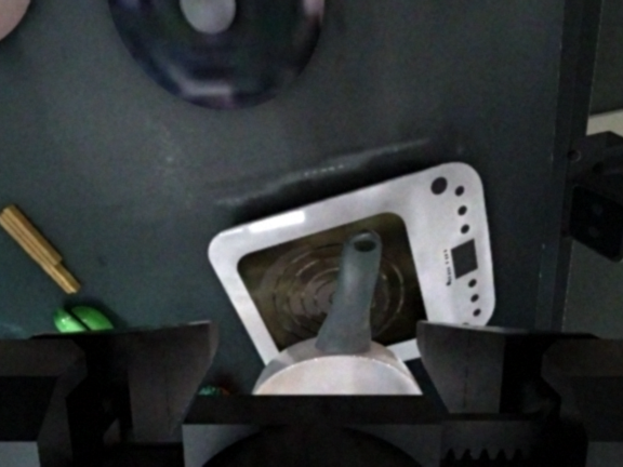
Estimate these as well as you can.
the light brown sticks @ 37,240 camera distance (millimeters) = 293
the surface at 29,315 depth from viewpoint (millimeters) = 333
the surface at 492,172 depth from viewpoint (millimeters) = 286
